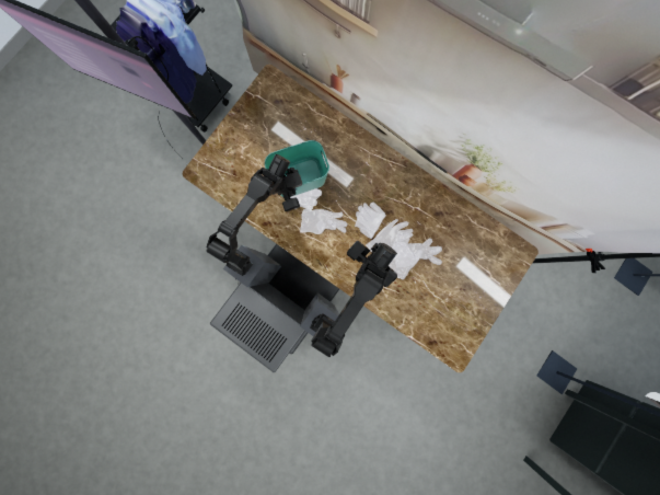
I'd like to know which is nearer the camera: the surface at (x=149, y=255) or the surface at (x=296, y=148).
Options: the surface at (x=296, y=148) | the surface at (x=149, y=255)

the surface at (x=296, y=148)

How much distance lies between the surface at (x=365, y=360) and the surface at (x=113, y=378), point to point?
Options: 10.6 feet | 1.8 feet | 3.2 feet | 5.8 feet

5.8 feet

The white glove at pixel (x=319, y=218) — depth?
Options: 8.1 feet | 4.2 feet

4.2 feet

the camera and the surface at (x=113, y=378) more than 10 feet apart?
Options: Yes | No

No

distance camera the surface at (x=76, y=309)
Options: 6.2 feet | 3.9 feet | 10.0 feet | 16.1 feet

6.2 feet

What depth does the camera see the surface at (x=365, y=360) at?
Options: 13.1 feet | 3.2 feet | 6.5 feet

6.5 feet

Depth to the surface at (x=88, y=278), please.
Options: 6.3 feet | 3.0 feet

6.3 feet

